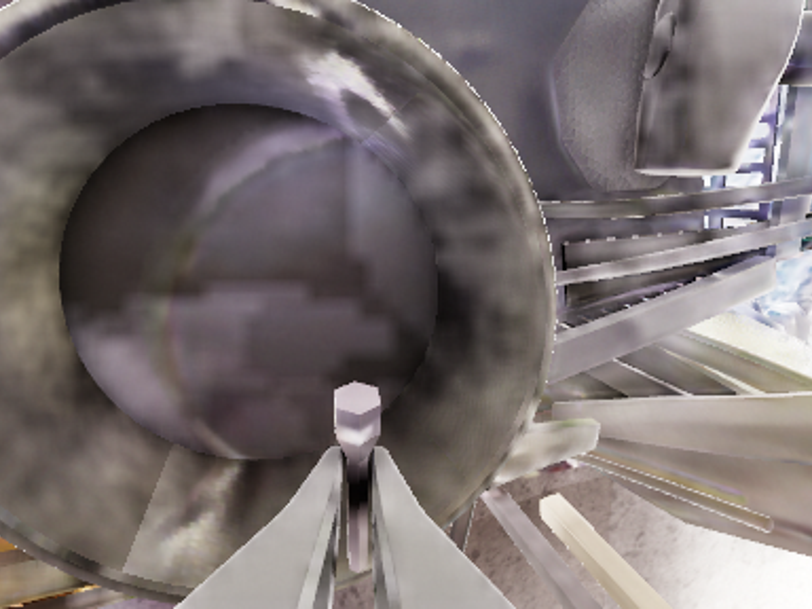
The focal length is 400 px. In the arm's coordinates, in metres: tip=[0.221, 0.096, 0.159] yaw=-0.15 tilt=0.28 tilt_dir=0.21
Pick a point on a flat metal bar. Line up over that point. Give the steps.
Flat metal bar: pixel (624, 250)
Spot straight below the gripper: (308, 335)
Error right in the image: about 0.260 m
Error up in the image: about 0.030 m
Image right, in the arm's axes = (cos(yaw), sin(yaw)) = (cos(-0.15), sin(-0.15)) = (0.989, -0.149)
Image up, in the arm's axes = (-sin(yaw), cos(yaw)) = (0.149, 0.989)
Move = error right * image right + error up * image up = 0.260 * (0.989, -0.149) + 0.030 * (0.149, 0.989) = (0.262, -0.009) m
New position = tip + move = (0.221, 0.096) + (0.262, -0.009) = (0.483, 0.087) m
Distance to move = sqrt(0.262^2 + (-0.009)^2) = 0.262 m
Lined up to begin with (within 0.02 m)? 0.262 >= 0.02, so no
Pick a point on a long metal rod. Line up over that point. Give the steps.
Long metal rod: pixel (677, 201)
Spot straight below the gripper: (308, 335)
Error right in the image: about 0.282 m
Error up in the image: about 0.069 m
Image right, in the arm's axes = (cos(yaw), sin(yaw)) = (cos(-0.15), sin(-0.15)) = (0.989, -0.149)
Image up, in the arm's axes = (-sin(yaw), cos(yaw)) = (0.149, 0.989)
Move = error right * image right + error up * image up = 0.282 * (0.989, -0.149) + 0.069 * (0.149, 0.989) = (0.289, 0.026) m
New position = tip + move = (0.221, 0.096) + (0.289, 0.026) = (0.510, 0.122) m
Distance to move = sqrt(0.289^2 + 0.026^2) = 0.290 m
Lined up to begin with (within 0.02 m)? 0.290 >= 0.02, so no
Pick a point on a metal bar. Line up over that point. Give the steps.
Metal bar: pixel (789, 233)
Spot straight below the gripper: (308, 335)
Error right in the image: about 0.366 m
Error up in the image: about 0.047 m
Image right, in the arm's axes = (cos(yaw), sin(yaw)) = (cos(-0.15), sin(-0.15)) = (0.989, -0.149)
Image up, in the arm's axes = (-sin(yaw), cos(yaw)) = (0.149, 0.989)
Move = error right * image right + error up * image up = 0.366 * (0.989, -0.149) + 0.047 * (0.149, 0.989) = (0.369, -0.008) m
New position = tip + move = (0.221, 0.096) + (0.369, -0.008) = (0.590, 0.088) m
Distance to move = sqrt(0.369^2 + (-0.008)^2) = 0.369 m
Lined up to begin with (within 0.02 m)? 0.369 >= 0.02, so no
